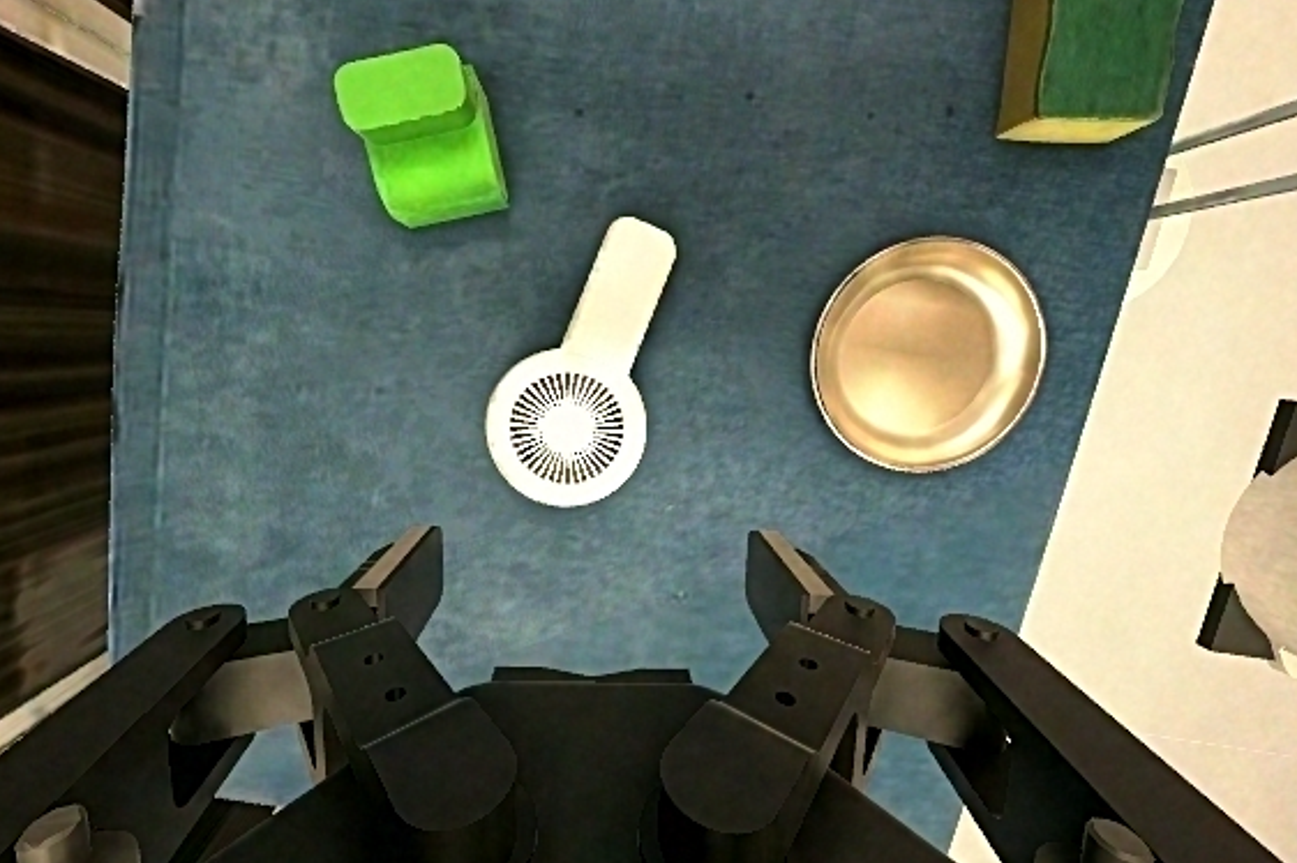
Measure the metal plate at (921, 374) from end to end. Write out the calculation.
True size: about 13.9 cm
Opposite edges: (842, 440), (1015, 267)
Size in pixels = sqrt((1015 - 842)^2 + (440 - 267)^2) = 245 px
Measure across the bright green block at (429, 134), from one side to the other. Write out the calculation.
True size: about 6.5 cm
Opposite edges: (367, 148), (491, 121)
Size in pixels = sqrt((491 - 367)^2 + (148 - 121)^2) = 127 px
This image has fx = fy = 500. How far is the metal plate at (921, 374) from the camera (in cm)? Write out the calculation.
Depth = focal length * true size / size in pixels = 500 * 13.9 / 245 = 28.4 cm
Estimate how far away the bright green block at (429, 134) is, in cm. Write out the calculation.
Depth = focal length * true size / size in pixels = 500 * 6.5 / 127 = 25.6 cm
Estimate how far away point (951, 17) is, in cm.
28.4
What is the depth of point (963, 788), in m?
0.082
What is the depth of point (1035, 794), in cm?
6.6
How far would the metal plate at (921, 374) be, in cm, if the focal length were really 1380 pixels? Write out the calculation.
Depth = focal length * true size / size in pixels = 1380 * 13.9 / 245 = 78.3 cm
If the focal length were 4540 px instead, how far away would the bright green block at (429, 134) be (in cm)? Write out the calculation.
Depth = focal length * true size / size in pixels = 4540 * 6.5 / 127 = 232.4 cm
